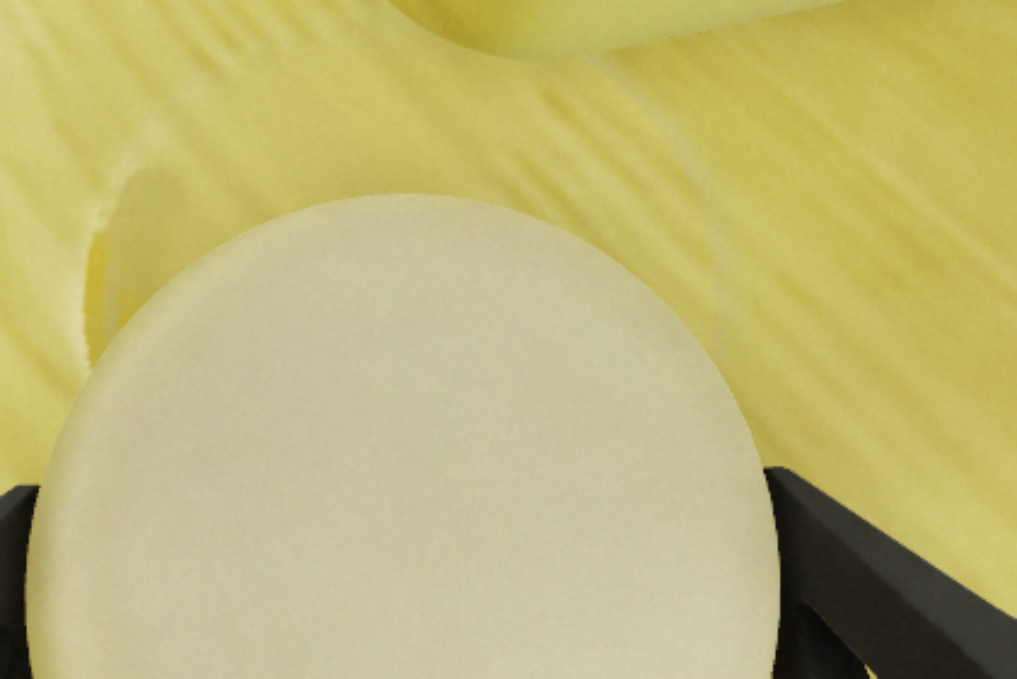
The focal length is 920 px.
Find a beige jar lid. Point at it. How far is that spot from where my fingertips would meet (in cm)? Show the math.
Where the fingertips would meet: at (406, 514), depth ≈ 10.9 cm
Beige jar lid: at (368, 547), depth ≈ 10.0 cm
Forward = object depth - fingertip depth = 10.0 - 10.9 = -0.9 cm
Right of the fingertips ≈ -0.4 cm
Down from the fingertips ≈ 0.1 cm
Total distance = sqrt(forward^2 + right^2 + down^2) = sqrt((-0.9)^2 + (-0.4)^2 + 0.1^2) = 1.0 cm
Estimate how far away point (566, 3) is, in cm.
13.2
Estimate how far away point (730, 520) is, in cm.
10.2
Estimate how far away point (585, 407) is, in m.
0.105
